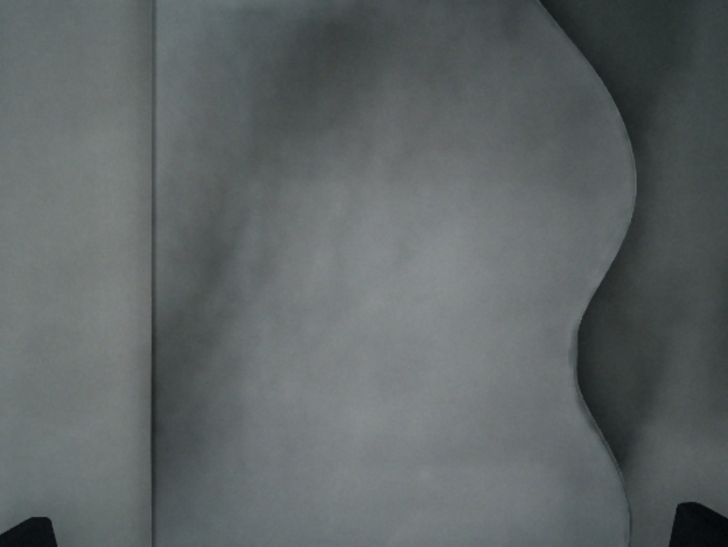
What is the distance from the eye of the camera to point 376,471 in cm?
10.7

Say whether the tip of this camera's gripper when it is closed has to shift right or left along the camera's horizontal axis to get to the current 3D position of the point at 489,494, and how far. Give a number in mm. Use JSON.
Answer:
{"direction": "right", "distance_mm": 20}

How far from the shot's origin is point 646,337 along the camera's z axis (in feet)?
0.407

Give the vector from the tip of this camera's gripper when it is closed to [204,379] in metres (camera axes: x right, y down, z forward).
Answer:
(-0.027, -0.026, 0.003)

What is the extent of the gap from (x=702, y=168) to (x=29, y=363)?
0.136 m

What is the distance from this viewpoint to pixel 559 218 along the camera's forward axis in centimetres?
10.6

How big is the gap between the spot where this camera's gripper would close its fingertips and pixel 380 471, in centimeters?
1.1

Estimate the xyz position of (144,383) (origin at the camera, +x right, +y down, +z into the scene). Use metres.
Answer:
(-0.043, 0.022, 0.127)

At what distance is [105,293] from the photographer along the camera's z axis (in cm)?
12.7

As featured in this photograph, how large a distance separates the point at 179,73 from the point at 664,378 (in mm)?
105

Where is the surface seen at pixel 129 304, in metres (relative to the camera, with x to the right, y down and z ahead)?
(-0.046, 0.006, 0.127)

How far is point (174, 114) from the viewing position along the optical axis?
107 mm

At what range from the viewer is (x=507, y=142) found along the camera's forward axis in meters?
0.106

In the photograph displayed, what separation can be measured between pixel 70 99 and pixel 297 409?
2.97 inches

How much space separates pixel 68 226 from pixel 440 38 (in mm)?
79

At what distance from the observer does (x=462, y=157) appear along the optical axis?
106mm

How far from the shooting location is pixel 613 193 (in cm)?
10.6

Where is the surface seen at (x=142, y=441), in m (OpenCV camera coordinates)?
(-0.043, 0.033, 0.127)

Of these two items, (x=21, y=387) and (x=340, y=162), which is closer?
(x=340, y=162)

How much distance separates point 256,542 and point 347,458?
2.1 centimetres

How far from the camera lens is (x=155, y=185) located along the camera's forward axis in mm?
108

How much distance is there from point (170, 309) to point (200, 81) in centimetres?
3.8

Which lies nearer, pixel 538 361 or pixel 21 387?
pixel 538 361
